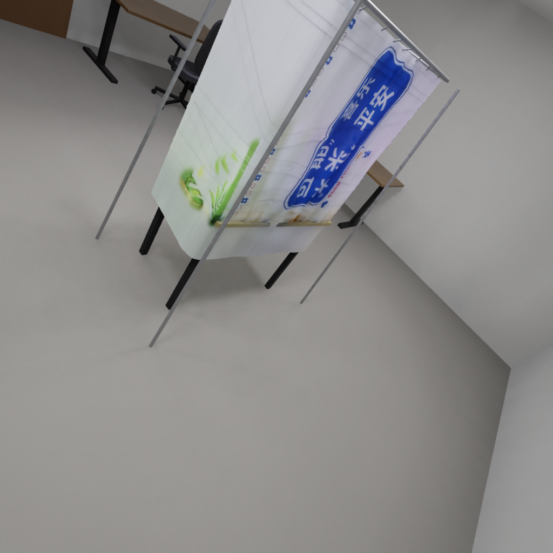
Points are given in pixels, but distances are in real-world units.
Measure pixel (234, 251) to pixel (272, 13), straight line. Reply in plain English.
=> The 3D distance between pixel (234, 251) and pixel (272, 13) comes to 3.7 feet.
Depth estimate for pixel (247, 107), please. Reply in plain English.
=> The distance between the lens and pixel (247, 107) is 5.0 feet.
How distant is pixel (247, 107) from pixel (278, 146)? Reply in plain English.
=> Going straight from pixel (278, 146) to pixel (247, 107) covers 0.7 feet.
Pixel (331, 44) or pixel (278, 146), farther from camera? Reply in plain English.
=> Comparing pixel (331, 44) with pixel (278, 146), the object at greater depth is pixel (278, 146).
